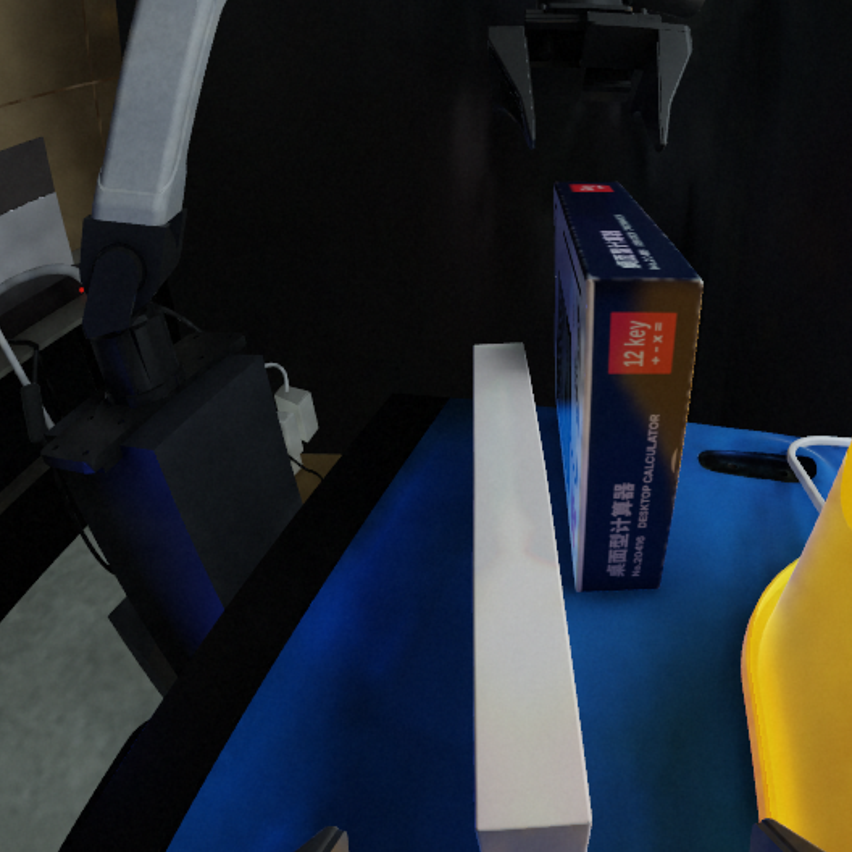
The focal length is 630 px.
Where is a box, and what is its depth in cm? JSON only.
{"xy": [512, 725], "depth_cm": 10.5}
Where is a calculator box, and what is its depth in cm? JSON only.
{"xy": [623, 329], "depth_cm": 19.0}
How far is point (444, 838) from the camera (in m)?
0.180
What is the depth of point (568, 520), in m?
0.301
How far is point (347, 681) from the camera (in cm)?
22.9
